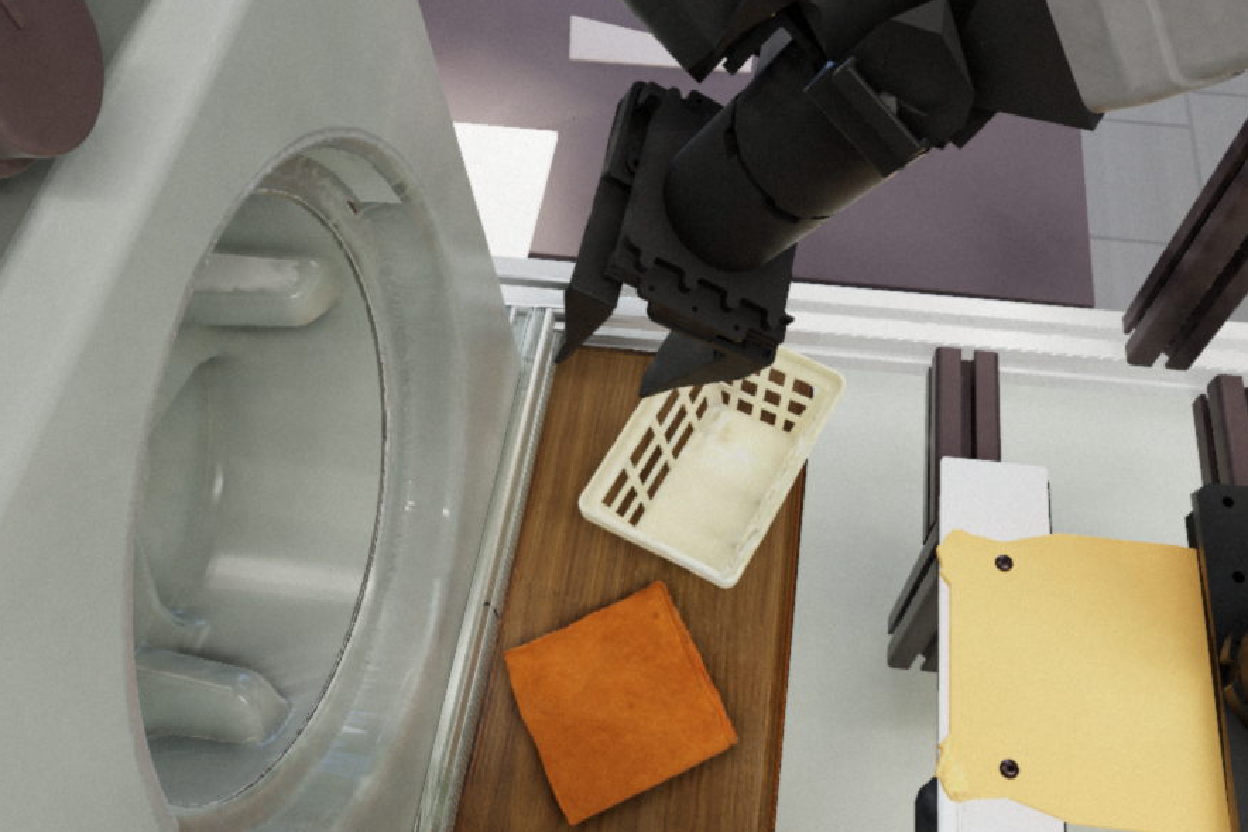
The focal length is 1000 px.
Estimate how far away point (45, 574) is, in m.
0.216
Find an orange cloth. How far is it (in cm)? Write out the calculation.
Location: (612, 704)
Edge pixels: (533, 740), (703, 662)
Size in pixels = sqrt((703 - 533)^2 + (740 - 662)^2) = 187 px
Actual size ≈ 10.2 cm
Depth = focal length * actual size / size in pixels = 1000 * 10.2 / 187 = 54.5 cm
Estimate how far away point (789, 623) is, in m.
0.584
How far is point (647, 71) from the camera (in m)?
0.982
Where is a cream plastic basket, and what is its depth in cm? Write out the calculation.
Location: (719, 527)
Edge pixels: (639, 404), (789, 488)
Size in pixels = sqrt((789 - 639)^2 + (488 - 404)^2) = 172 px
Actual size ≈ 10.1 cm
Depth = focal length * actual size / size in pixels = 1000 * 10.1 / 172 = 58.7 cm
